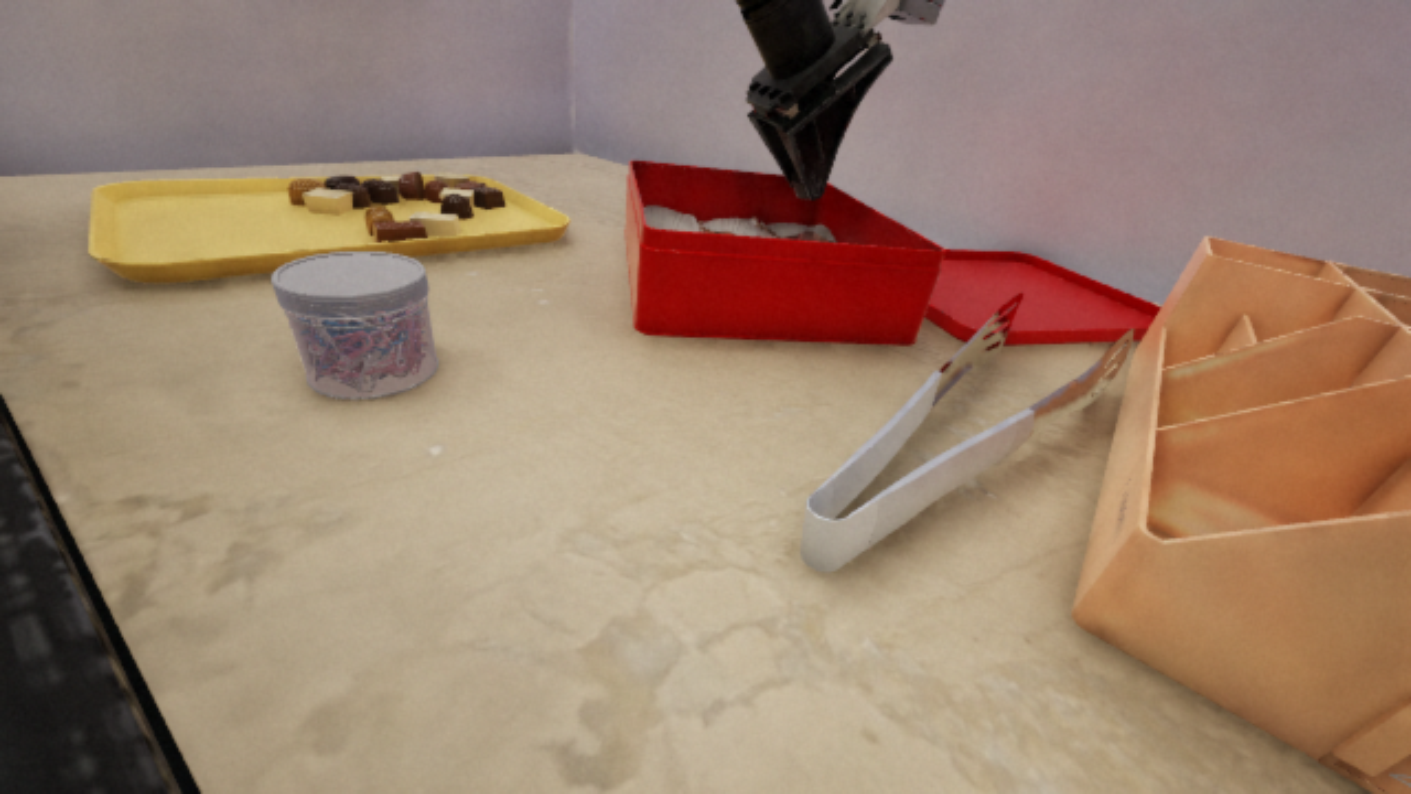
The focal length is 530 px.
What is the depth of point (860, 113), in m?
0.671
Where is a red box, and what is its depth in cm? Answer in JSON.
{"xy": [686, 279], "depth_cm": 31.5}
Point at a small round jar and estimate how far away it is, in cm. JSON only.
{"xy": [336, 356], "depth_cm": 22.7}
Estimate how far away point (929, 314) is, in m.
0.408
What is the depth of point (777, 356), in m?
0.329
